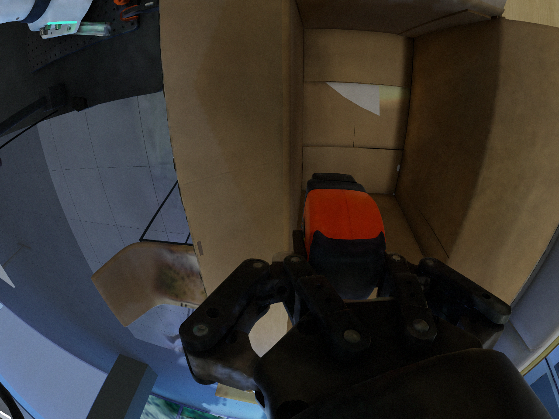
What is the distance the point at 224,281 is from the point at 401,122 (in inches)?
18.25

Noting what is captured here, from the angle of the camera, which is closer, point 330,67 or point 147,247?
point 330,67

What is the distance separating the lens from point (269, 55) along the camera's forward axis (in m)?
0.178

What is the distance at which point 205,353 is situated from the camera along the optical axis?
2.91 inches

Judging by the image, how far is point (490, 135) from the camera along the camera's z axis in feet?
0.616

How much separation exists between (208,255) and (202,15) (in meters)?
0.208

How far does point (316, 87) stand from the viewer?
0.427m

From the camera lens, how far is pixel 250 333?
86.8 centimetres

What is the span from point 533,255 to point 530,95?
0.489ft

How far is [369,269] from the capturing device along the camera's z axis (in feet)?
0.390

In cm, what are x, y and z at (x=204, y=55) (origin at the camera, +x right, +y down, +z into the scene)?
(-5.5, -11.2, 15.7)

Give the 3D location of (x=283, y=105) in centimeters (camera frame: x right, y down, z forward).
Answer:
(0.4, -8.8, 20.5)

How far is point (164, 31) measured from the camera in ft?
0.442

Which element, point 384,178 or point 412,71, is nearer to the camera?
point 412,71

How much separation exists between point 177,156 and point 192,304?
1.253 m

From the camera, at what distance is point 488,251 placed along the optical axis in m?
0.210

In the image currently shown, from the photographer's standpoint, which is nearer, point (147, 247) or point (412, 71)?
point (412, 71)

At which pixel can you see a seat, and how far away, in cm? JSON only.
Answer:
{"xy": [146, 263], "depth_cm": 113.8}
